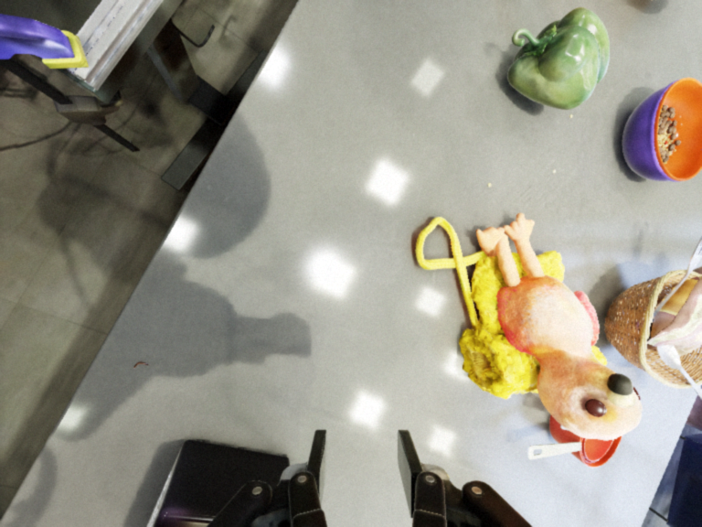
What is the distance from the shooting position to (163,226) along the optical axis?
1018 mm

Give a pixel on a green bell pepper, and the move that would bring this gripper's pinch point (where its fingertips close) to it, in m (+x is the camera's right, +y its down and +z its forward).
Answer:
[538, 66], offset (0.194, -0.321, 0.124)

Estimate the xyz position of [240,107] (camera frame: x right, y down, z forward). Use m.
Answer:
(-0.101, -0.142, 0.249)

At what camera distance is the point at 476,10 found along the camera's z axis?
0.314 m

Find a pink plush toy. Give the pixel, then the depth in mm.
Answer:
[559,338], 273 mm

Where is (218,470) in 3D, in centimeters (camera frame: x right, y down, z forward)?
(-11.7, 18.3, 24.1)

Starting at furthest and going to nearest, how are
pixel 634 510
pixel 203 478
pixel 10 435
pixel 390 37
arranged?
pixel 10 435 > pixel 634 510 > pixel 390 37 > pixel 203 478

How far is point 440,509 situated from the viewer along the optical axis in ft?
0.349

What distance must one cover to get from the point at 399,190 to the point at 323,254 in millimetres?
113

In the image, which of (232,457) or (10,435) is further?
(10,435)

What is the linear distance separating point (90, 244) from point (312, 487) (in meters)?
1.240

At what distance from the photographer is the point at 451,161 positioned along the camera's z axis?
1.059 ft

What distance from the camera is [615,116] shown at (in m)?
0.402

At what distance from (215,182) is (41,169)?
1130mm

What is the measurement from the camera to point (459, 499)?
0.386 feet

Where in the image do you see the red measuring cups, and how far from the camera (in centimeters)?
(562, 436), 39.9 centimeters

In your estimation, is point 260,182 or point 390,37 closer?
point 260,182

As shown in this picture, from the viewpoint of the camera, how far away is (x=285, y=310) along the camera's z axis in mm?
279

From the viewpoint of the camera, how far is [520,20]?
1.095 feet

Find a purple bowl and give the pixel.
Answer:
(639, 159)

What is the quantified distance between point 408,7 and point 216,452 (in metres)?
0.488

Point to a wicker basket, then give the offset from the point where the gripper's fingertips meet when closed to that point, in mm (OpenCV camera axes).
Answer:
(611,323), offset (391, -19, 248)
